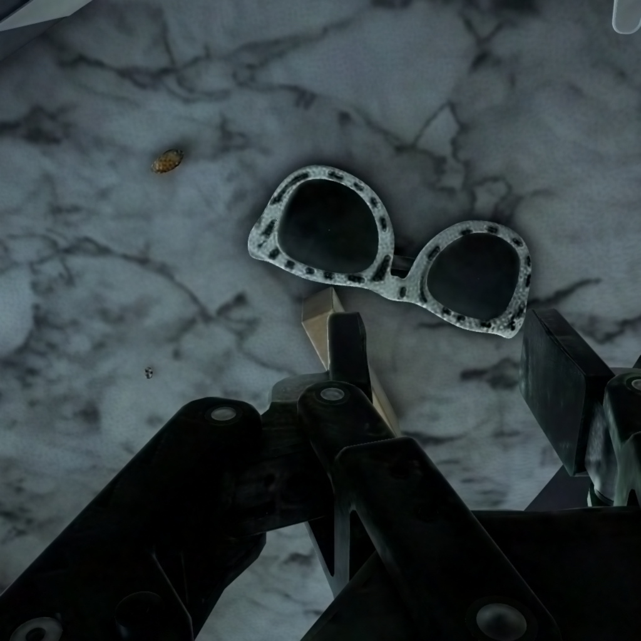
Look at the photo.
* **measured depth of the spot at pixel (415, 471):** 9.4 centimetres
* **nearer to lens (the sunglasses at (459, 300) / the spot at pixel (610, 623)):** the spot at pixel (610, 623)
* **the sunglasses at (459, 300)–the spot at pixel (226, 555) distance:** 19.4 centimetres
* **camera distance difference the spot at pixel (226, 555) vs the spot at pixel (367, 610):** 3.8 centimetres
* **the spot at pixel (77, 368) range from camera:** 32.8 centimetres
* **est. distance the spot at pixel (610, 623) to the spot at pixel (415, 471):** 2.8 centimetres
